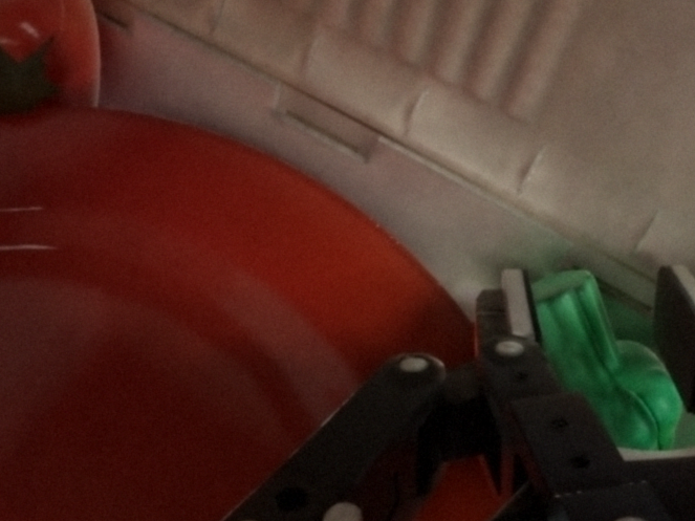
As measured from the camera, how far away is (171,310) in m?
0.186

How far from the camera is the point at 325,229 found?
0.188m

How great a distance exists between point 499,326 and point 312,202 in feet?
0.242

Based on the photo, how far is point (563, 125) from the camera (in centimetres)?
16.1

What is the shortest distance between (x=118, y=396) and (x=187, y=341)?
0.025 metres

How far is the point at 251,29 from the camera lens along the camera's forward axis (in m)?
0.194

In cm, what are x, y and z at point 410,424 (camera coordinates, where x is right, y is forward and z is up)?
(1.0, 10.6, -2.7)

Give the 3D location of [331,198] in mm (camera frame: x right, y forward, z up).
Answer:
(-5, 192, 18)

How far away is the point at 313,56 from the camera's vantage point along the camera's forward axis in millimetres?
187

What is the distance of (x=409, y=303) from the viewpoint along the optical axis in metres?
0.177

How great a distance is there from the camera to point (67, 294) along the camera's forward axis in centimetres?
18.3

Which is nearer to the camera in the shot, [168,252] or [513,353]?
[513,353]

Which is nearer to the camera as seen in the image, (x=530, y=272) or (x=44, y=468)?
(x=44, y=468)

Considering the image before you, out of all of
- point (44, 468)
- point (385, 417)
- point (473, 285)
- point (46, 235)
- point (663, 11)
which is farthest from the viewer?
point (473, 285)

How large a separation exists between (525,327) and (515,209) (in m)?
0.056

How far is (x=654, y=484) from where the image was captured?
0.084m

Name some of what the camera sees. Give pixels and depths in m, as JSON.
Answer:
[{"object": "toy tomato", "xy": [17, 23], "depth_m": 0.175}]

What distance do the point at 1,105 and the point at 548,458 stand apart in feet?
0.607
